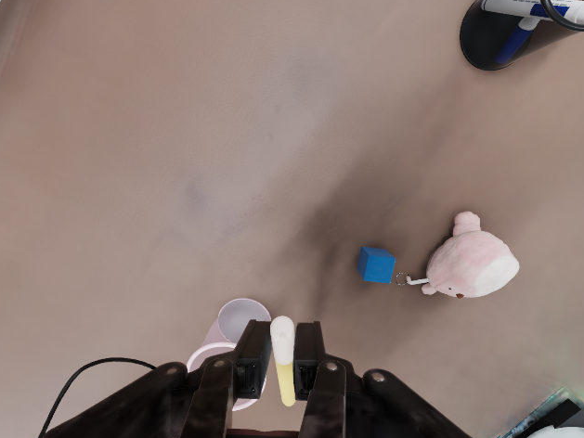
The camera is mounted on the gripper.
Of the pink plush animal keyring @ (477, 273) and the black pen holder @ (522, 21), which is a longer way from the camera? Probably the pink plush animal keyring.
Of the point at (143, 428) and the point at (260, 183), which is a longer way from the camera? Probably the point at (260, 183).
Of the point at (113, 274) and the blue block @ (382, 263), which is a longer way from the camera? Probably the point at (113, 274).
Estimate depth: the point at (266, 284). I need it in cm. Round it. That's 34 centimeters.
